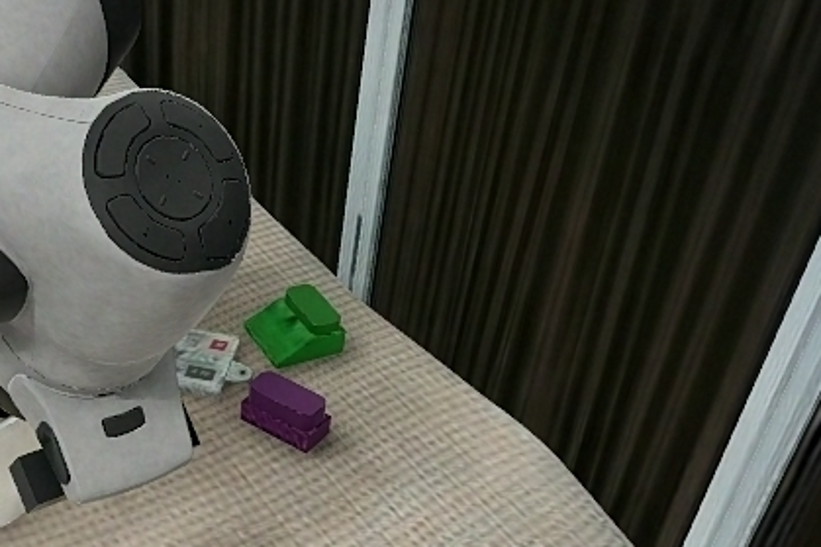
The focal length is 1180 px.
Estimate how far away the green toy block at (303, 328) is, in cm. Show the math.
True span ≈ 7.2 cm
Opposite edges: (266, 358), (333, 305)
Span in pixels = √((333 − 266)² + (358 − 305)²) = 85 px
Depth = focal length × true span ÷ span in pixels = 1180 × 7.2 ÷ 85 = 100.0 cm
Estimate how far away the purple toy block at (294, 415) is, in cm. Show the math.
True span ≈ 7.0 cm
Opposite edges: (249, 391), (328, 433)
Span in pixels = √((328 − 249)² + (433 − 391)²) = 89 px
Depth = focal length × true span ÷ span in pixels = 1180 × 7.0 ÷ 89 = 92.8 cm
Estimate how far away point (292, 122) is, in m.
1.499
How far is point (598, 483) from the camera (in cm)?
126.4
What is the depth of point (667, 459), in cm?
116.4
